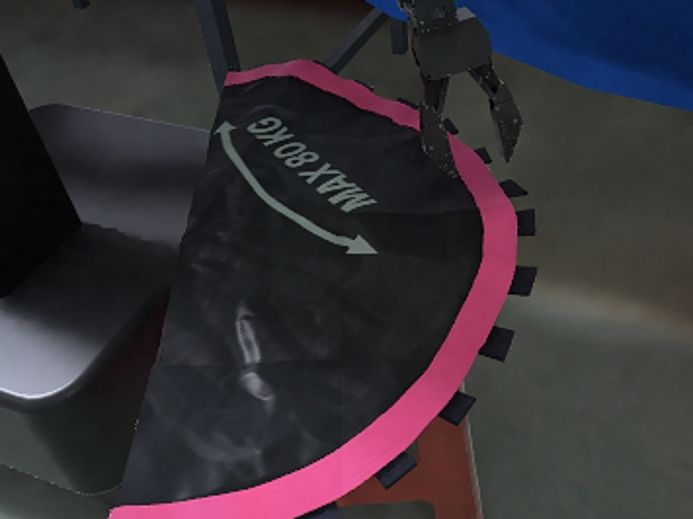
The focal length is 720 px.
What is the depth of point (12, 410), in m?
0.916
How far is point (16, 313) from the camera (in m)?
1.022
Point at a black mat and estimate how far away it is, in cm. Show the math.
Location: (272, 399)
Opposite edges: (164, 319), (474, 403)
Size in pixels = √((474 − 164)² + (403 − 319)²) = 321 px
Physical size ≈ 32.5 cm
Distance from the camera = focal length × physical size ÷ size in pixels = 720 × 32.5 ÷ 321 = 72.9 cm
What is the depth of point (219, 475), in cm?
60.9
